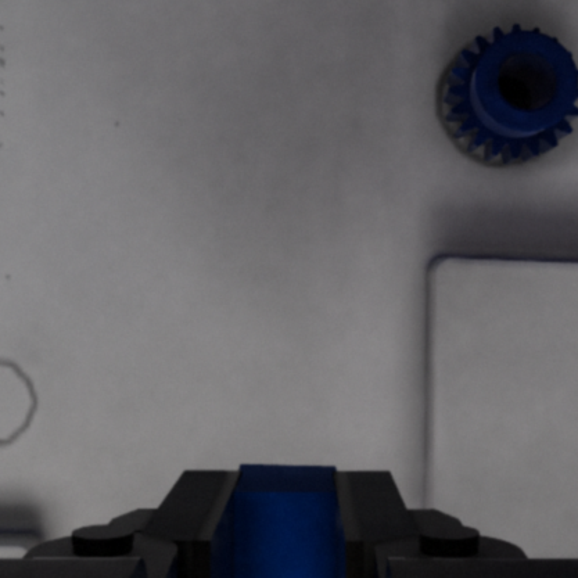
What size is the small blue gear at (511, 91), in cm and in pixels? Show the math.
Real size ≈ 2.2 cm
Opposite edges: (485, 40), (542, 153)
Apparent size = √((542 − 485)² + (153 − 40)²) = 127 px
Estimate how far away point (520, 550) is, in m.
0.091
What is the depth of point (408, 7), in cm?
19.5
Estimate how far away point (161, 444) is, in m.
0.191
